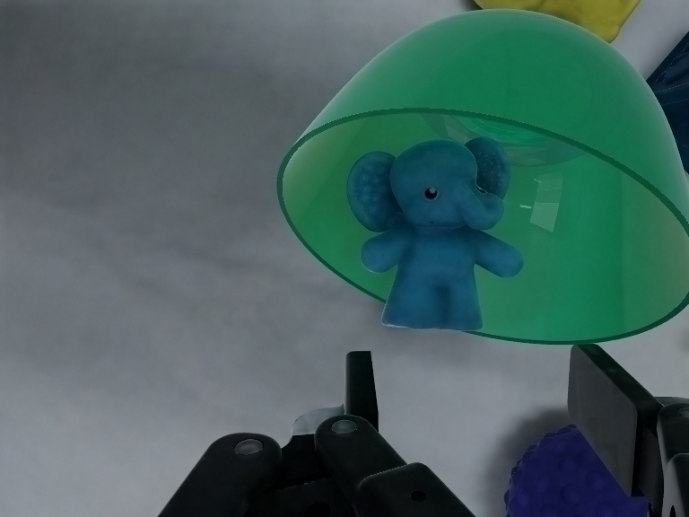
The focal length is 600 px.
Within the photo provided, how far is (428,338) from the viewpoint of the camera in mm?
307

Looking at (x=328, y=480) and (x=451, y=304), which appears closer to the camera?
(x=328, y=480)

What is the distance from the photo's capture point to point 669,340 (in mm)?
328

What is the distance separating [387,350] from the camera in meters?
0.304

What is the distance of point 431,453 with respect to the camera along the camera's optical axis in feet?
1.026

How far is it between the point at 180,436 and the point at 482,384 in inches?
6.09

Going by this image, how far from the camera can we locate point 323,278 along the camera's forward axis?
296 mm

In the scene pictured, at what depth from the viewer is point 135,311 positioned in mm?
284

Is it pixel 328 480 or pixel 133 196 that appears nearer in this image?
pixel 328 480

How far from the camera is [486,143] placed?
0.278m

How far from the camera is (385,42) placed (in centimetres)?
29.0

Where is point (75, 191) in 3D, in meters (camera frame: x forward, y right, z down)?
(0.275, -0.123, -0.031)

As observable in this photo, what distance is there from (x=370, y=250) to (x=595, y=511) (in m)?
0.142

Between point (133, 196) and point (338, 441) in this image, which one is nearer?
point (338, 441)

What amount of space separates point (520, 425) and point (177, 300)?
0.623 feet

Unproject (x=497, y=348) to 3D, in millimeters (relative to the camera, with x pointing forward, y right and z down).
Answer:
(313, 80, 47)

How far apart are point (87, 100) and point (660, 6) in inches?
11.36
